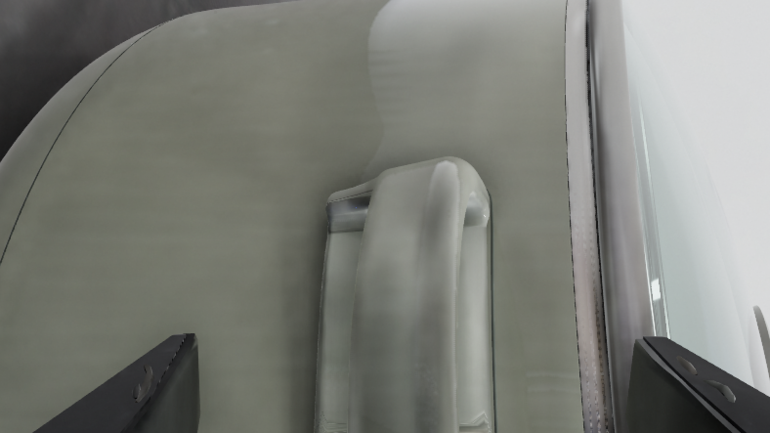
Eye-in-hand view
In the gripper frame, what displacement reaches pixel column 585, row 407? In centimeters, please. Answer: right 2.4 centimeters, down 1.5 centimeters and forward 1.9 centimeters
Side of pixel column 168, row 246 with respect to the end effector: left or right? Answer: left
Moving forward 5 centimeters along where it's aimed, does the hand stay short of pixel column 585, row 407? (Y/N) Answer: N
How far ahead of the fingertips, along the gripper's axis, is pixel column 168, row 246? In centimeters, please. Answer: 5.1 centimeters
